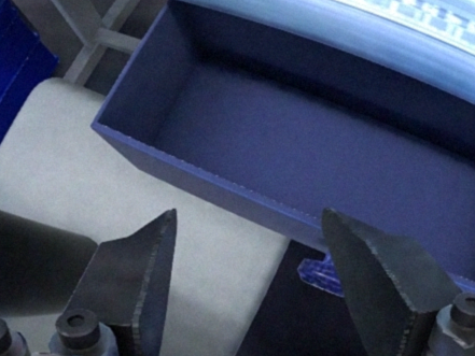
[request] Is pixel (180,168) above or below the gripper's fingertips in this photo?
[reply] Above.
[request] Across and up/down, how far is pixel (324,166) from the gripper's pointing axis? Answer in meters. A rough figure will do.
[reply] 0.05 metres right, 0.02 metres down.
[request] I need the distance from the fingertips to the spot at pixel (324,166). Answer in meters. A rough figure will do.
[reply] 0.12 metres.
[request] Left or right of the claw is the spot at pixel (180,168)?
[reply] Left.
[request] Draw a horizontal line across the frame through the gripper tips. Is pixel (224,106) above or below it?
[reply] Above.
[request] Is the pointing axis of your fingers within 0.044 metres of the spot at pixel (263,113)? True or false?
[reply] True.
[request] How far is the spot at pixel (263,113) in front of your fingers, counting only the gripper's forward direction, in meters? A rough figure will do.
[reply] 0.13 metres.
